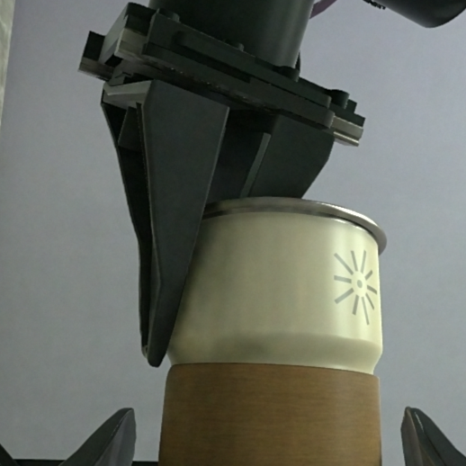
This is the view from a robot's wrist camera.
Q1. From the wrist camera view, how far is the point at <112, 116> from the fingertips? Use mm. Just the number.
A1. 144

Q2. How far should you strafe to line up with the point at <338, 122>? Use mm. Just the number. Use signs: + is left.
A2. -23

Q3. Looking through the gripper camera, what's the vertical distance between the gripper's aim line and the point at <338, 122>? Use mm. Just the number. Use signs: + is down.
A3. -109

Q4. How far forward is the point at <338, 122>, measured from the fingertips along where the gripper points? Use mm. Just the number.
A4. 15

